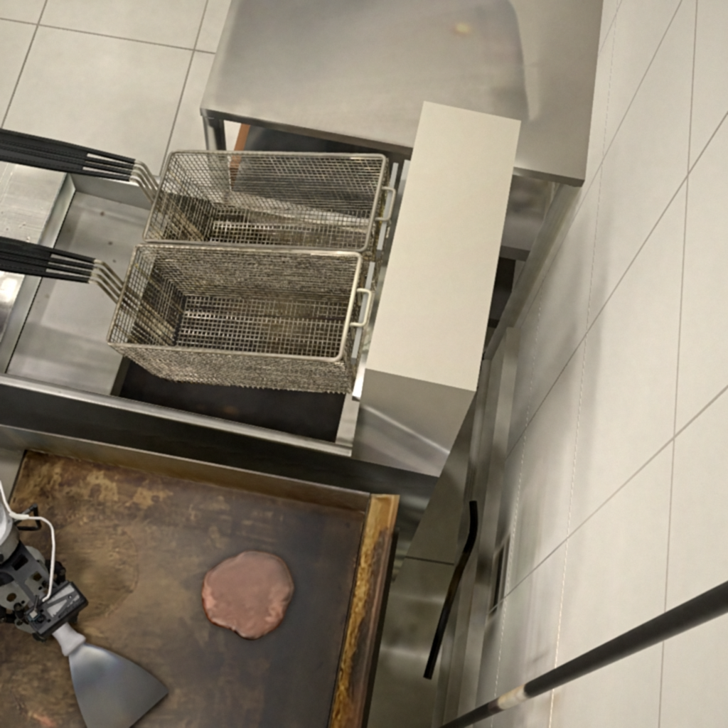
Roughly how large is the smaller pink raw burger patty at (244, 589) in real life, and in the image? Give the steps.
True size ≈ 12.2 cm
Endpoints: (207, 571), (286, 610)
Apparent size = √((286 - 207)² + (610 - 571)²) = 88 px
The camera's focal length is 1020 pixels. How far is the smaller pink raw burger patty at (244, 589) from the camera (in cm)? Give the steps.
Depth = focal length × true size / apparent size = 1020 × 12.2 / 88 = 141.4 cm
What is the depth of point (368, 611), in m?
1.315
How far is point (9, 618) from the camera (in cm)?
129.6
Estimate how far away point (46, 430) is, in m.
1.662
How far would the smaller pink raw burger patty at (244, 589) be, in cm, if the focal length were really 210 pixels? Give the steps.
Depth = focal length × true size / apparent size = 210 × 12.2 / 88 = 29.1 cm
